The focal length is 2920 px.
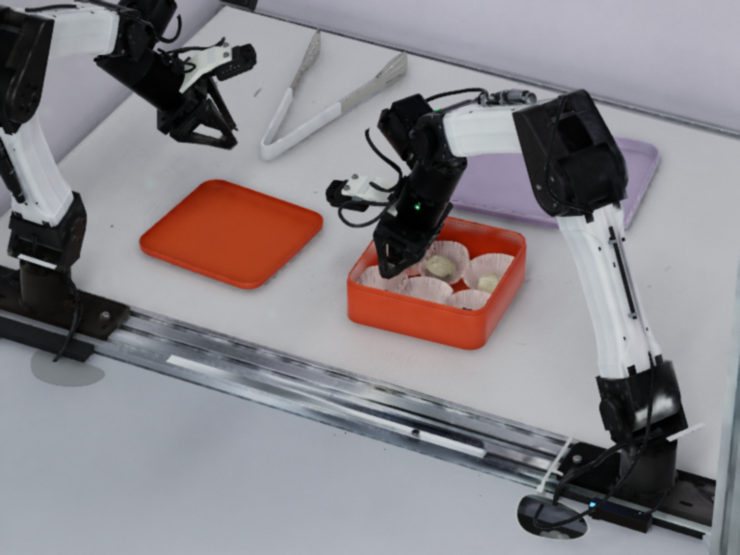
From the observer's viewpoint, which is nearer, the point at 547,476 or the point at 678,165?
the point at 547,476

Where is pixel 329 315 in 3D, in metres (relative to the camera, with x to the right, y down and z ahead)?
(-0.051, 0.048, 3.655)

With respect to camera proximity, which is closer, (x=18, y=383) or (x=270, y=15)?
(x=18, y=383)

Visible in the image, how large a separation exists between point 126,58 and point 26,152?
23.2cm

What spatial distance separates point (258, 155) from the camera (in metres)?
3.95

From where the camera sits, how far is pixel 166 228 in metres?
3.81

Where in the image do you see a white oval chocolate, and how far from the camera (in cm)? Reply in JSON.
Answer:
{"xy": [434, 262], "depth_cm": 370.1}

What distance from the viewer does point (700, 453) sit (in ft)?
11.27

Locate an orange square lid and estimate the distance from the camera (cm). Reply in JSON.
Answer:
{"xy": [204, 224], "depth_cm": 381.6}

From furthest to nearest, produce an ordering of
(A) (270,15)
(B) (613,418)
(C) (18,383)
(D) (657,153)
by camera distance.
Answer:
1. (A) (270,15)
2. (D) (657,153)
3. (C) (18,383)
4. (B) (613,418)

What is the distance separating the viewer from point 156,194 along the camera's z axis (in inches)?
152.47

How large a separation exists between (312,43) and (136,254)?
0.57m

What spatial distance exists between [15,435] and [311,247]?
51.8 centimetres

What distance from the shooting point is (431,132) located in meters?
3.44

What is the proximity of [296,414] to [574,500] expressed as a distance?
365 millimetres

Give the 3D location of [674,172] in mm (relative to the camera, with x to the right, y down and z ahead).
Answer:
(410, -140, 3918)

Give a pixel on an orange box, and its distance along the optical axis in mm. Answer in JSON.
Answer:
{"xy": [482, 236], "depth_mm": 3727}

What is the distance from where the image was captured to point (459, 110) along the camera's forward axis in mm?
3420

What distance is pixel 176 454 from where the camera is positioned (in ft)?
11.26

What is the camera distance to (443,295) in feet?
12.03
